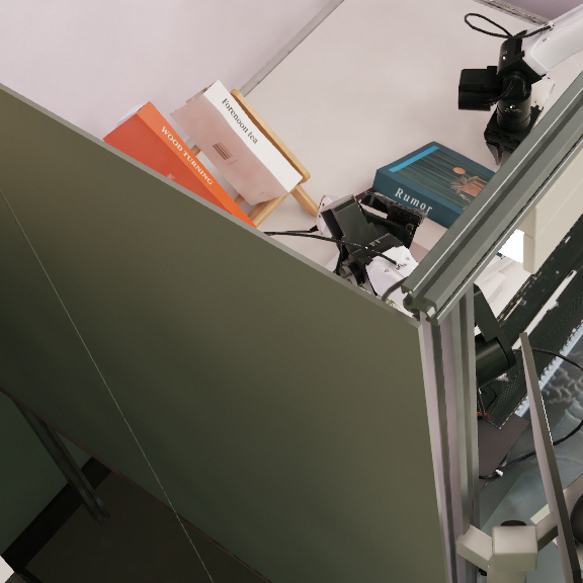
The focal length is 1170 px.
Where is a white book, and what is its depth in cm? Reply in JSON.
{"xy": [205, 130], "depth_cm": 201.9}
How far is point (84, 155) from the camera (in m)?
1.020
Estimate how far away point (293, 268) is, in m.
0.905
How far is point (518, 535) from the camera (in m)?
1.096
